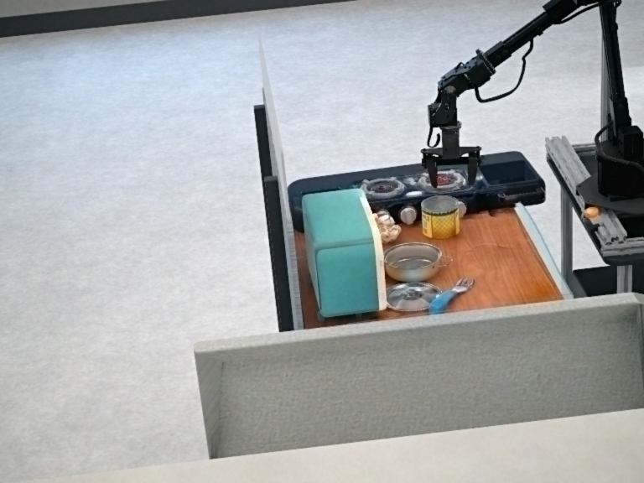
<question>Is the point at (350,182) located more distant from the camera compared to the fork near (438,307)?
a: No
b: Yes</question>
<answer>b</answer>
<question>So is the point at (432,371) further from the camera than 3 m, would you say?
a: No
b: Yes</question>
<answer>a</answer>
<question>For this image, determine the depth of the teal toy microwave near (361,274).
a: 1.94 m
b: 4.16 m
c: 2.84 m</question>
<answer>a</answer>
